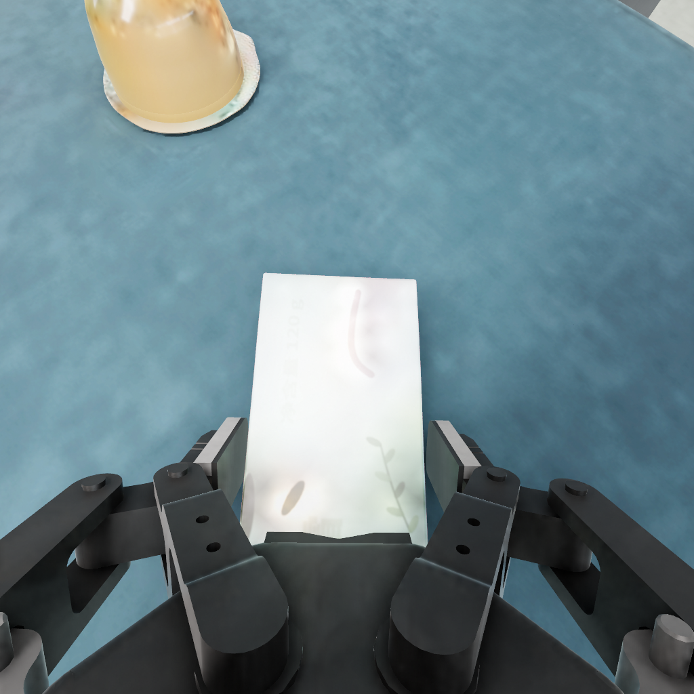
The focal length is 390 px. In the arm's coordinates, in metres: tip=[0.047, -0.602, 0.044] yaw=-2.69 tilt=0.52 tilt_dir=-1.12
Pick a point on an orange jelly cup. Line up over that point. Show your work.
Orange jelly cup: at (150, 43)
Going straight down, the gripper lands at: (337, 445)
Offset right in the picture ≈ -0.092 m
Offset up in the picture ≈ 0.181 m
Picture right, in the arm's axes = (cos(yaw), sin(yaw)) = (cos(-2.69), sin(-2.69)) = (-0.900, -0.436)
Picture up, in the arm's axes = (-sin(yaw), cos(yaw)) = (0.436, -0.900)
Move = offset right · picture right + offset up · picture up = -0.092 · (-0.900, -0.436) + 0.181 · (0.436, -0.900) = (0.162, -0.123) m
New position = tip + move = (0.047, -0.602) + (0.162, -0.123) = (0.209, -0.725) m
Distance to move = √(0.162² + (-0.123)²) = 0.203 m
Lined up already (within 0.02 m)? 0.203 ≥ 0.02, so no
